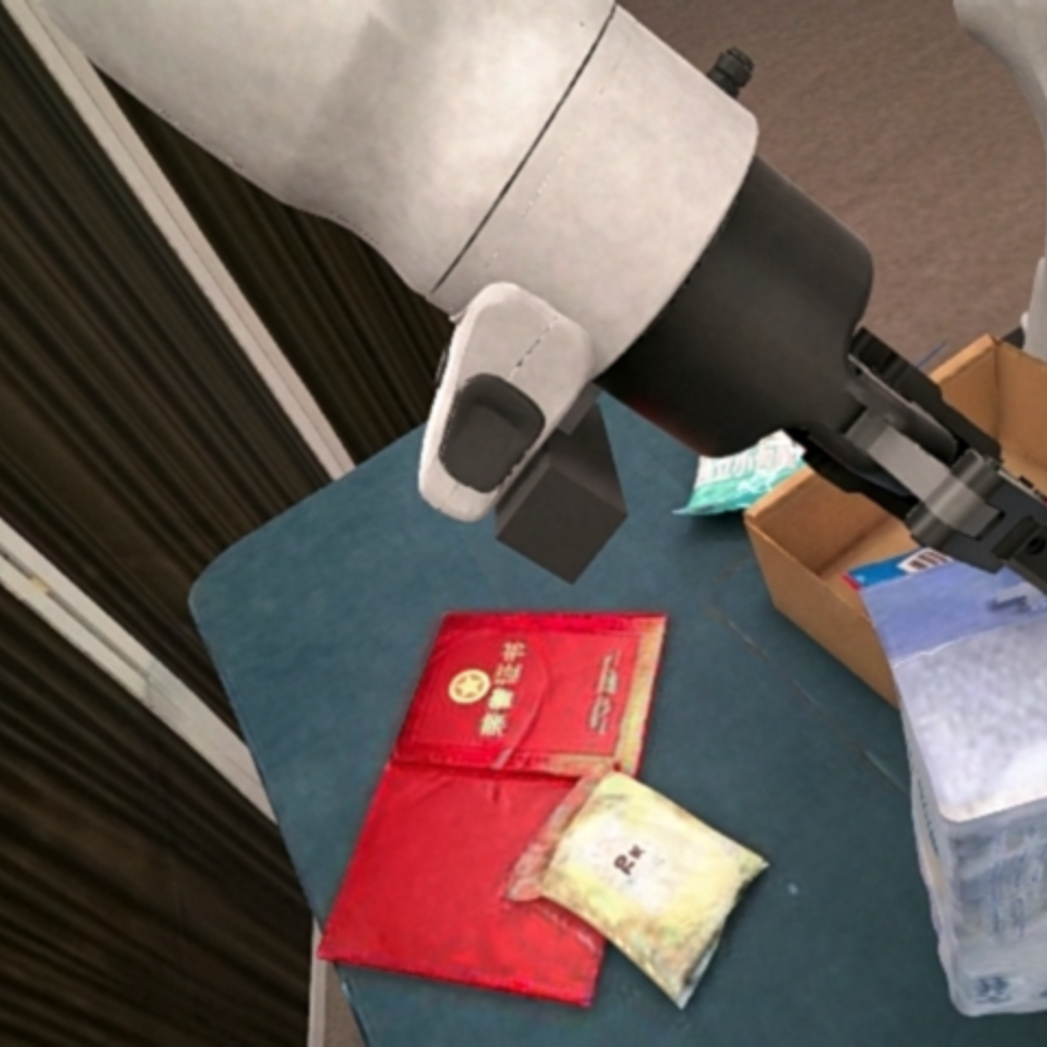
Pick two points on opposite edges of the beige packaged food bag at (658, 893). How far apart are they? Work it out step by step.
Physical size ≈ 15.1 cm
Endpoints: (545, 821), (721, 933)
Apparent size = √((721 - 545)² + (933 - 821)²) = 209 px
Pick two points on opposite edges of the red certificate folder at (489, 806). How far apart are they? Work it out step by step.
Physical size ≈ 31.1 cm
Endpoints: (454, 983), (528, 613)
Apparent size = √((528 - 454)² + (983 - 613)²) = 377 px
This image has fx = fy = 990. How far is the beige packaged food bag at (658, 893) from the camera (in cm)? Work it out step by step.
Depth = focal length · physical size / apparent size = 990 · 15.1 / 209 = 71.5 cm
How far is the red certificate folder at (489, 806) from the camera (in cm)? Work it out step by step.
Depth = focal length · physical size / apparent size = 990 · 31.1 / 377 = 81.7 cm
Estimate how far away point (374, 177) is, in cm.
23.0
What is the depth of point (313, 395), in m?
1.723
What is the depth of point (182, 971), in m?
1.173
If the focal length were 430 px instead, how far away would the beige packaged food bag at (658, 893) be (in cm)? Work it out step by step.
Depth = focal length · physical size / apparent size = 430 · 15.1 / 209 = 31.1 cm
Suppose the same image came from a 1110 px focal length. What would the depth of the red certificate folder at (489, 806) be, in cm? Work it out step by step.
Depth = focal length · physical size / apparent size = 1110 · 31.1 / 377 = 91.6 cm
